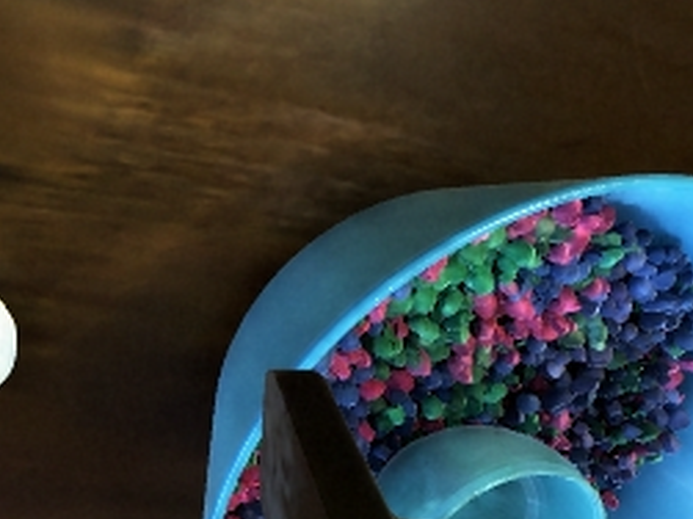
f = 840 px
1. Determine whether pixel x=120, y=349 is located at a distance greater than 4.2 in from the camera. Yes or no?
yes
2. How much distance separates the camera from pixel x=84, y=404, in inches?
9.0 in
3. which one closer to camera, pixel x=95, y=385 or pixel x=12, y=183?
pixel x=12, y=183
4. Pixel x=666, y=271 vs pixel x=202, y=122: is the first one farther from the camera? Yes or no?
yes
5. Give me the range from the camera to pixel x=249, y=136. Answer in inches.
8.5 in
